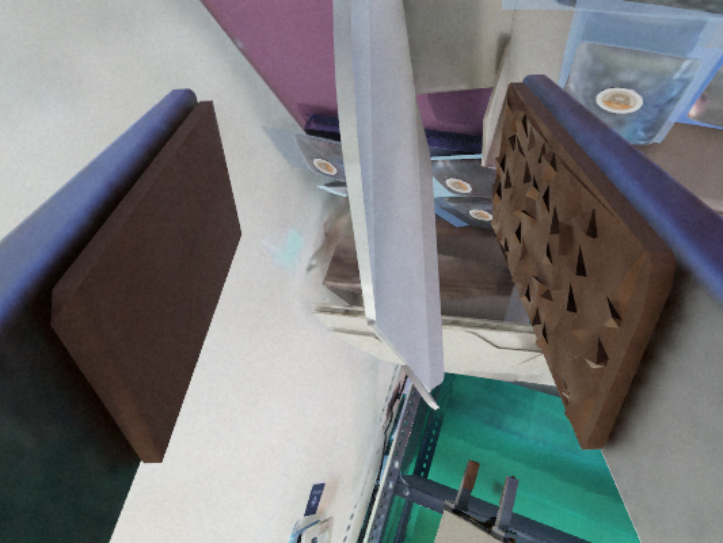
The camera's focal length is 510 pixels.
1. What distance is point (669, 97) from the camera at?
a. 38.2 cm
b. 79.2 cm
a.
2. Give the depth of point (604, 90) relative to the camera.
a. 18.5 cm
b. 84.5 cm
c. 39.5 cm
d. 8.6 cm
c.
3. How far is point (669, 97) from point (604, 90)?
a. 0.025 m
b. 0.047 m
b.
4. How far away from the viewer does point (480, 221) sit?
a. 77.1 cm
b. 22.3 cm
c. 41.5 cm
a.
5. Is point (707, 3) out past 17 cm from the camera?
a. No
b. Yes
b.
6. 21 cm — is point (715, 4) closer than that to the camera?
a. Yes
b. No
b.
